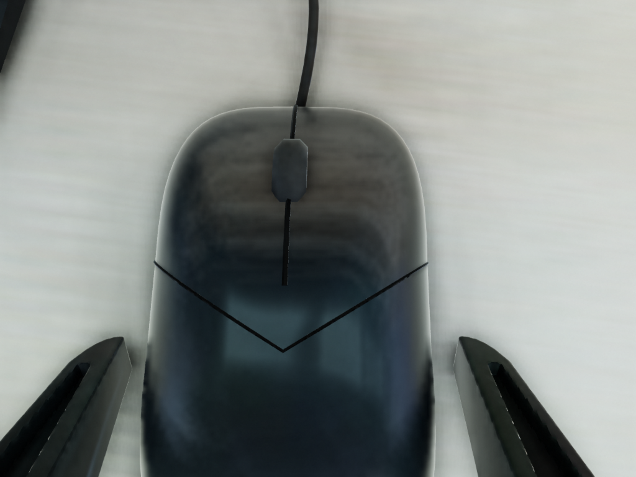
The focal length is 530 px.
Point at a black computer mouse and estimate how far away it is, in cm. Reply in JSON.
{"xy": [238, 360], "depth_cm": 8.0}
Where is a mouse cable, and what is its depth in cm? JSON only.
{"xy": [309, 72], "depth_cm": 11.7}
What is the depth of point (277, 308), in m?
0.082
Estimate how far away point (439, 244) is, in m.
0.116
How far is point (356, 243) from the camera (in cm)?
8.7
